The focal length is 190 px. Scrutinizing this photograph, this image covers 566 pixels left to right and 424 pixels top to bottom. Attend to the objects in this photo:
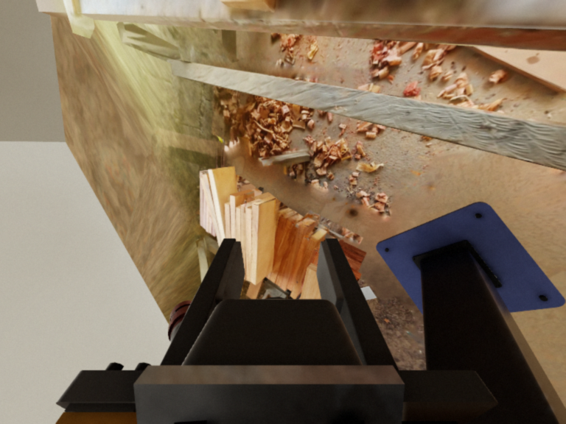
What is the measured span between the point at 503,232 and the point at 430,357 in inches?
21.40

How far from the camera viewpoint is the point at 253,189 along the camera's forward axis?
24.40 inches

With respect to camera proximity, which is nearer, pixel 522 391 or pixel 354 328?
pixel 354 328

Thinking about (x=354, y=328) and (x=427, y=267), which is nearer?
(x=354, y=328)

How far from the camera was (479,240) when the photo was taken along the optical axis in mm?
680

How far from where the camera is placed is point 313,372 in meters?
0.02

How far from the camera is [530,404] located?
0.28 metres

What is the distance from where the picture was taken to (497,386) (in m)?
0.32

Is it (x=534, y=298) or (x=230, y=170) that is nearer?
(x=230, y=170)

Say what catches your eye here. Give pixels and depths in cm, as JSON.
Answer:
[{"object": "pale wooden block", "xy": [249, 235], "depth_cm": 50.1}, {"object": "orange-brown wooden block", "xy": [277, 254], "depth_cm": 56.9}]

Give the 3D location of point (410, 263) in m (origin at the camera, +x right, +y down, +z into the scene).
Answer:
(0.570, 0.228, 0.828)

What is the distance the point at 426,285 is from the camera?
2.078ft

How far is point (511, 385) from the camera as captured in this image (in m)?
0.31

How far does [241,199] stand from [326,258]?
1.465 ft

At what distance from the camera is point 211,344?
25mm

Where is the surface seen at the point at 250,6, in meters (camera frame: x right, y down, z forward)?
(-0.038, -0.244, 0.221)

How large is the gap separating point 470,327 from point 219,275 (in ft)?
2.03
